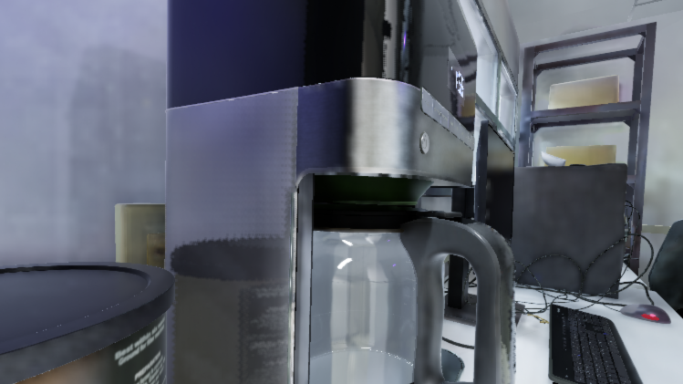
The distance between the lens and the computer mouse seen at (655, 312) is 740 mm.
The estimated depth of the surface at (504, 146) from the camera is 839 mm.
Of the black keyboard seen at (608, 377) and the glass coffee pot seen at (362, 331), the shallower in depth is the glass coffee pot.
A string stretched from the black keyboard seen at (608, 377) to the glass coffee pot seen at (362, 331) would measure 635 mm.
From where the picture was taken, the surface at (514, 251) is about 1157 mm away.
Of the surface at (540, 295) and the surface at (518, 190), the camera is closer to the surface at (540, 295).
